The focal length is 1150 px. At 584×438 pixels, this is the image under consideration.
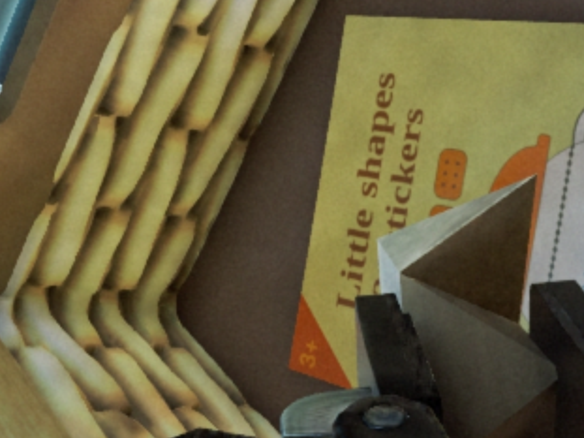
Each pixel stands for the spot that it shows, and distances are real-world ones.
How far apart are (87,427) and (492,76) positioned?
137 mm

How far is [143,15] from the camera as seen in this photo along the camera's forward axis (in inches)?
12.07

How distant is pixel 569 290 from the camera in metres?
0.164

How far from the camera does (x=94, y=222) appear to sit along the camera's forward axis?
0.339 meters

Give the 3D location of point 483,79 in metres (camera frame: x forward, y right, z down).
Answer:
(0.293, 0.049, -0.036)

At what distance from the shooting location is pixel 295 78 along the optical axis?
1.135ft

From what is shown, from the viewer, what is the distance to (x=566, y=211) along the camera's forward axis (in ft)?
0.897

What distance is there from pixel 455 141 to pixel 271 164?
7.1 centimetres

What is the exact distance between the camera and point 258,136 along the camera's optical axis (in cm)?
35.5

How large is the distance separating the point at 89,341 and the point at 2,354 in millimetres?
32

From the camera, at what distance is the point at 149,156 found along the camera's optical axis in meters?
0.337

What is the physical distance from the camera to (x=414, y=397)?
0.135 meters

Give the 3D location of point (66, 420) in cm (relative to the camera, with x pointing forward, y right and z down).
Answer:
(29.6, -5.8, 5.2)

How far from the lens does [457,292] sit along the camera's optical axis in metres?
0.171

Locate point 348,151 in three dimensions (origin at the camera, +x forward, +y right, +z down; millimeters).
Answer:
(325, 16, -19)

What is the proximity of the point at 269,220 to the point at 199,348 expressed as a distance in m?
0.047

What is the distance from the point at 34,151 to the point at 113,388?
0.068 meters

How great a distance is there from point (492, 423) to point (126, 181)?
199 millimetres
